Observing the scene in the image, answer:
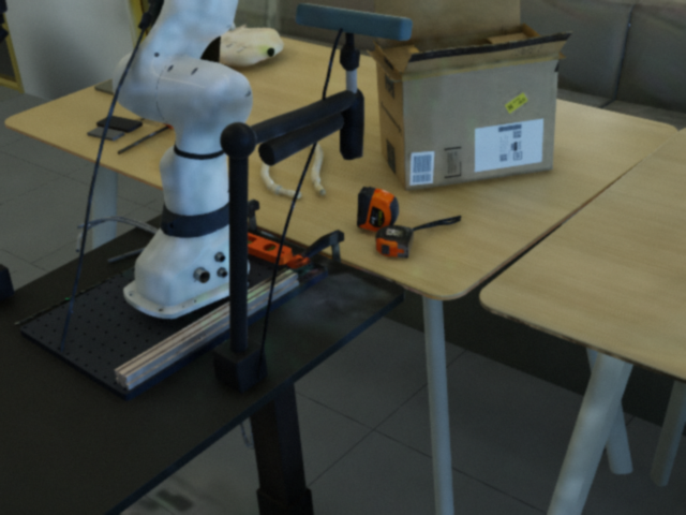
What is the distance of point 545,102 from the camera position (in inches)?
80.38

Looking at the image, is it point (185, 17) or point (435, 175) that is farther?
point (435, 175)

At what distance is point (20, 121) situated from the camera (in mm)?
2601

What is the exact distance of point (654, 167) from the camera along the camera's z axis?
2105 mm

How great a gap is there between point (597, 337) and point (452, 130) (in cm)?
61.9

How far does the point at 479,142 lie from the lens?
205.9 centimetres

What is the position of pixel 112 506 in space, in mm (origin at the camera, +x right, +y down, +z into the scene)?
(-305, 329, 1298)

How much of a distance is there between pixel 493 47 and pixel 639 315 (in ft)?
1.955

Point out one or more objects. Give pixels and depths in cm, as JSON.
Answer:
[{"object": "measuring tape", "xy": [374, 205], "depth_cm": 191.4}, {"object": "white rope", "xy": [315, 175], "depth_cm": 215.6}]

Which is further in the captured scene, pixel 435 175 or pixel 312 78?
pixel 312 78

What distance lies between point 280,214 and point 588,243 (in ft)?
2.057

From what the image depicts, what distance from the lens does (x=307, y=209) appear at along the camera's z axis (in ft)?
6.734

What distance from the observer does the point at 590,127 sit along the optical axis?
2318 mm

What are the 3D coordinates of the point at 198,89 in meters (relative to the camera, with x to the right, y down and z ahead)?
(-0.216, -0.251, 1.472)

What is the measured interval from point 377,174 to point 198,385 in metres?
0.822

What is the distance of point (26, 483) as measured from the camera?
1.349 meters

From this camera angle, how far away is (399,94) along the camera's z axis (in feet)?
6.561
